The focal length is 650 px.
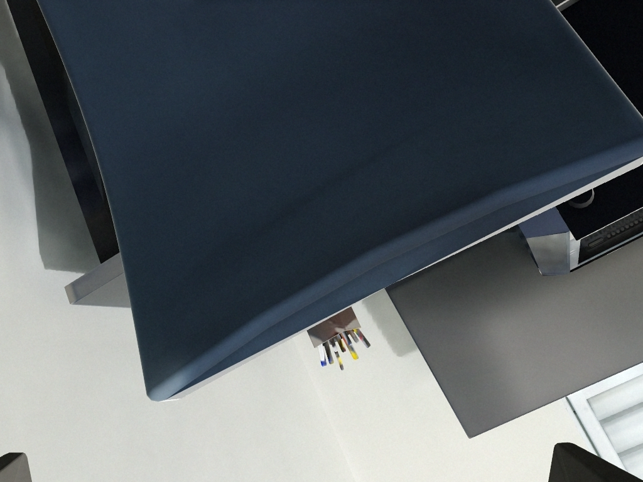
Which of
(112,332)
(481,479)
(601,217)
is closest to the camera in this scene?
(601,217)

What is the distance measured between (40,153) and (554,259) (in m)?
0.74

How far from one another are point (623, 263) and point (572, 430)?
0.38 metres

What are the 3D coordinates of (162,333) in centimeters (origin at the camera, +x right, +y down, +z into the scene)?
(-14.0, 8.2, 57.6)

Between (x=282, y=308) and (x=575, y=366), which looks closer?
(x=282, y=308)

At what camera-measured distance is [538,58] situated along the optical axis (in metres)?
0.54

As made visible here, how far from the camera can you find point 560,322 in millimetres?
1117

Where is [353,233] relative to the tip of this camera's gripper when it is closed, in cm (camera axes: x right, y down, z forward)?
(3.1, -4.7, 42.6)

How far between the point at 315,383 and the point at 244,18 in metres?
0.96

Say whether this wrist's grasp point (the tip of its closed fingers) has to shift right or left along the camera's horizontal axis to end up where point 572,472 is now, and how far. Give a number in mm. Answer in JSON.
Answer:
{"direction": "right", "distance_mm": 45}

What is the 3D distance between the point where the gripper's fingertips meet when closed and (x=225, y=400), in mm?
1009

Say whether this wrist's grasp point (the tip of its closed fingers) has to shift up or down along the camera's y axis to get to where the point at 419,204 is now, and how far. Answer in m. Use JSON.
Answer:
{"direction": "up", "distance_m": 0.071}

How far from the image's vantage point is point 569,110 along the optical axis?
20.14 inches

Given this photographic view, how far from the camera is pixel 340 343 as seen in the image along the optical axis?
4.002ft

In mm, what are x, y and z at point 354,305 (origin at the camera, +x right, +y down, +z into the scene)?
(73, 143, 1450)

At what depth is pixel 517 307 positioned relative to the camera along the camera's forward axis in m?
1.13

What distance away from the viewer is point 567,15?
0.65m

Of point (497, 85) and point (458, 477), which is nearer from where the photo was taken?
point (497, 85)

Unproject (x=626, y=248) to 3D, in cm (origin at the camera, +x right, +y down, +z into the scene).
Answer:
(50.7, 1.2, 107.9)

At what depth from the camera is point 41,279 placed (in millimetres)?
831

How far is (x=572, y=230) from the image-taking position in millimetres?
618

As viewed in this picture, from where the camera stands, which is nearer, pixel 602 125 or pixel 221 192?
pixel 602 125

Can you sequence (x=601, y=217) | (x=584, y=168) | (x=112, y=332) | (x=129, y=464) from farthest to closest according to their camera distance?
(x=112, y=332) > (x=129, y=464) > (x=601, y=217) > (x=584, y=168)

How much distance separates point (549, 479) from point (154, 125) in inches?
24.52

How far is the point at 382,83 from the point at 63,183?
23.41 inches

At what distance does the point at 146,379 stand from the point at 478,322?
2.372ft

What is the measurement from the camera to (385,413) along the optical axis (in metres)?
1.39
